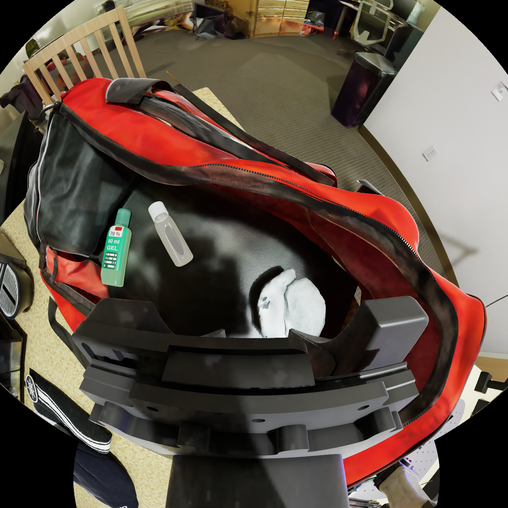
Query: How far does the hand have to reach forward to get level with the green bottle at (116,245)? Measure in mm.
Result: 124
Query: Looking at this wrist-camera photo, should the end effector go up or down to be pointed right at the small clear bottle at (168,240)?
Result: up
Query: how far sideways is the small clear bottle at (168,240) from the tool tip
Measure in mm. Positive means right.
Result: -112
Query: Left or right: which way must the jaws travel to line up with the green bottle at (116,245)?
Result: left
Query: Tell the distance of the fingers tips to the spot at pixel (135,203). Measure in mm.
Result: 277
Query: how much do we translate the arm in the plane normal to the approach direction to target the spot at pixel (394,227)
Measure in mm. Count right and down as positive.
Result: (95, -85)
Query: What is the fingertip distance to the spot at pixel (366,213)? Measure in mm.
Result: 119
